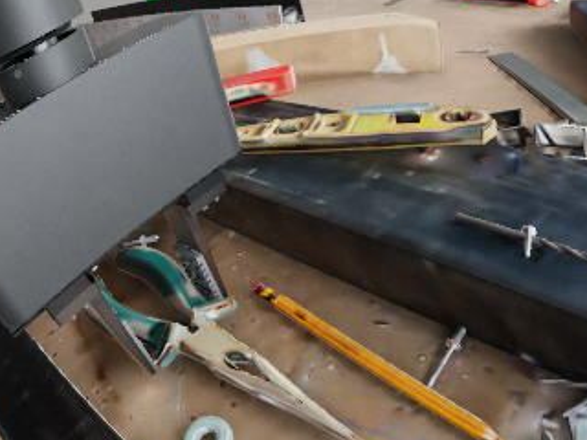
[request] If I'm looking through this camera, how far away is the yellow-gold metal bar at 400,118?
(A) 32.4 cm
(B) 9.3 cm
(C) 14.1 cm
(D) 21.3 cm
[reply] A
[request] Say the depth of the point at 171,184.
(A) 23.1 cm
(B) 12.8 cm
[reply] A
[request] What's the 3D distance the point at 514,264 to the yellow-gold metal bar at 400,118?
(A) 36.5 cm
(B) 14.9 cm
(C) 23.3 cm
[reply] B
